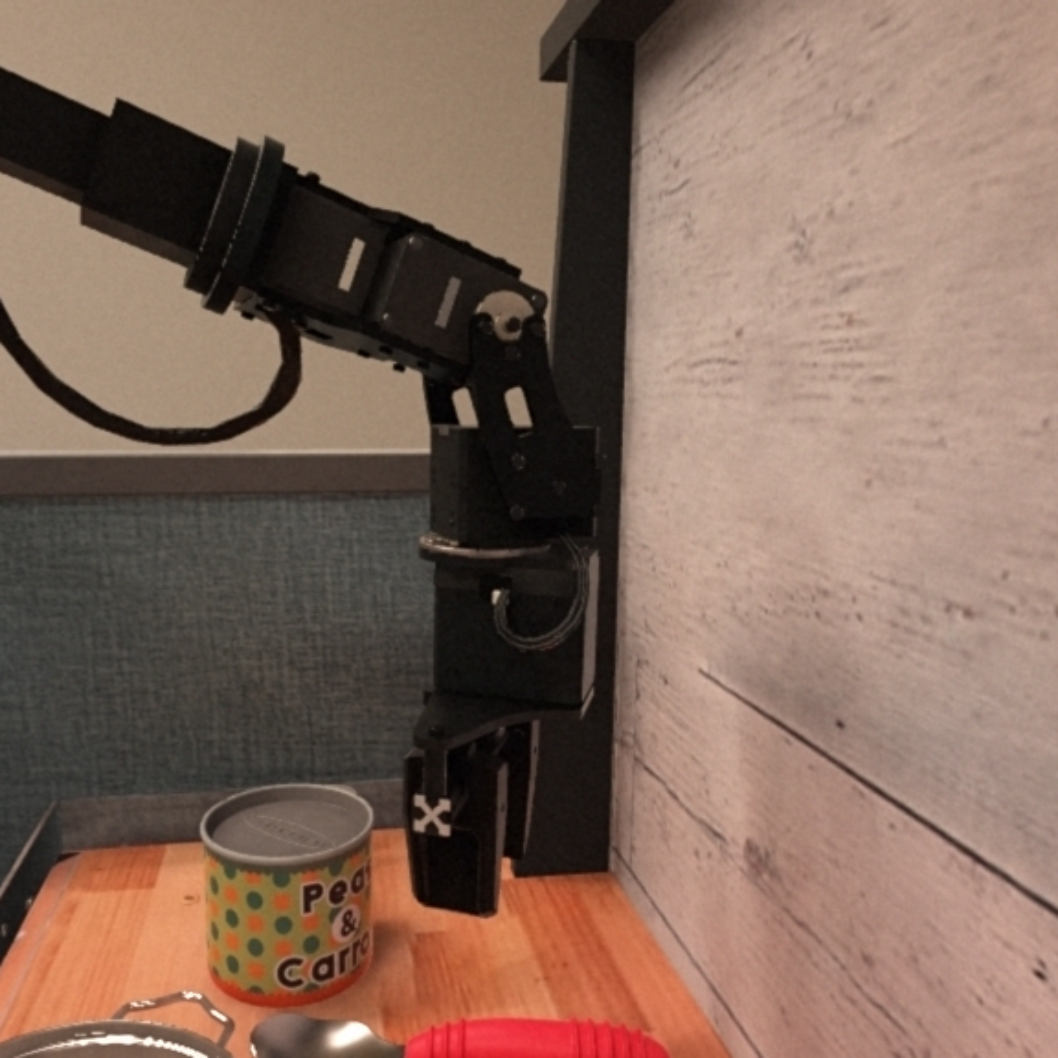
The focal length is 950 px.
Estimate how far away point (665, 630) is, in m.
0.385
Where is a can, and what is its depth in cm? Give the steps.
Pixel: (261, 875)
Edges: (287, 784), (287, 1008)
Size in the image = 1008 - 784 = 224 px
Actual size ~ 8.9 cm
Depth = focal length * actual size / size in the image = 950 * 8.9 / 224 = 37.7 cm
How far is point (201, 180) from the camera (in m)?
0.242
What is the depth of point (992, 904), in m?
0.205
